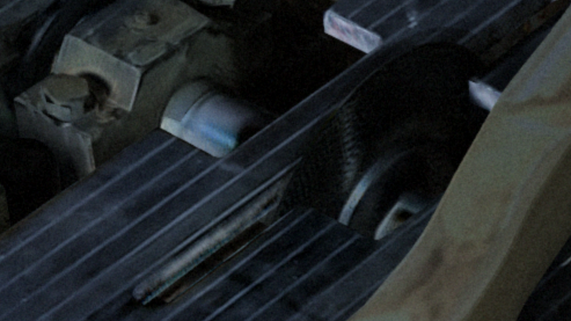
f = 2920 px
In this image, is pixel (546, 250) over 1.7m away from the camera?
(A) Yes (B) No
(B) No
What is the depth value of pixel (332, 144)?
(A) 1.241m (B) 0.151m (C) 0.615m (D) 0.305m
(A) 1.241m
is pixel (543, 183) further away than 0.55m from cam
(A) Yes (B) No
(A) Yes
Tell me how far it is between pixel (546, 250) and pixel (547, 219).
0.018m
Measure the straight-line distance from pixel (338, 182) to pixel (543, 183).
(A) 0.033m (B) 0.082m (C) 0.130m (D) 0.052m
(C) 0.130m
